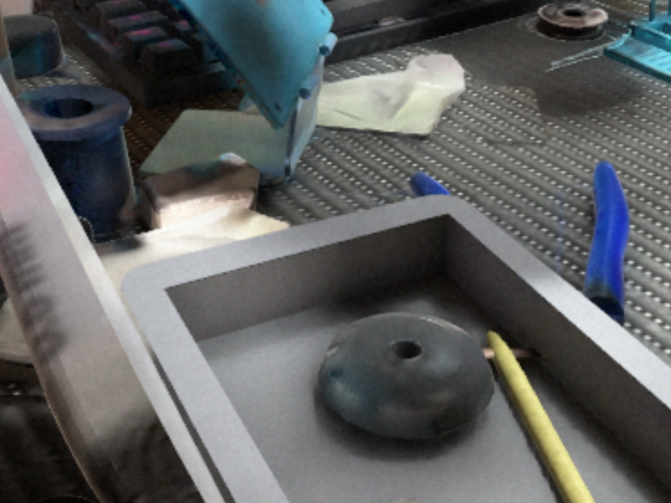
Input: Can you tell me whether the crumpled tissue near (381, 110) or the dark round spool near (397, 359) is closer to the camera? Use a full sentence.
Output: Looking at the crumpled tissue near (381, 110) and the dark round spool near (397, 359), the camera sits closer to the dark round spool.
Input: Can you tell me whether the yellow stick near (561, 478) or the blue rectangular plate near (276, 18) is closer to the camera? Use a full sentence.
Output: Looking at the yellow stick near (561, 478) and the blue rectangular plate near (276, 18), the camera sits closer to the yellow stick.
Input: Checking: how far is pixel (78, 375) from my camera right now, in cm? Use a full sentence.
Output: Relative to the camera, pixel (78, 375) sits at a depth of 8 cm.
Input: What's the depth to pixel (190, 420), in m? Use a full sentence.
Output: Looking through the camera, pixel (190, 420) is about 0.23 m away.
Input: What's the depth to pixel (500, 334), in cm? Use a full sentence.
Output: The distance between the lens and pixel (500, 334) is 29 cm.
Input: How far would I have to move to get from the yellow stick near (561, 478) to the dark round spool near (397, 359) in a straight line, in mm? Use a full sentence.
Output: From the yellow stick near (561, 478) to the dark round spool near (397, 359) it is 53 mm.
